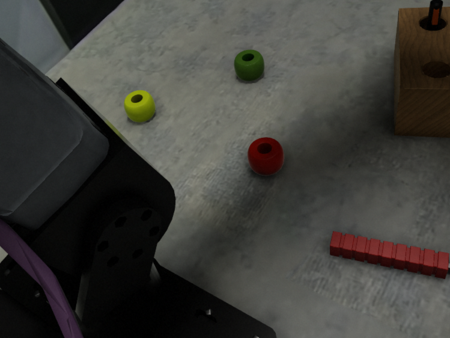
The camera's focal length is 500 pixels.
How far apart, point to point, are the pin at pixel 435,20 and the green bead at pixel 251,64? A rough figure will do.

6 in

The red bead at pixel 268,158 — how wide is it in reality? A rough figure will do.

1 in

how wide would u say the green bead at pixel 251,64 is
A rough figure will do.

1 in

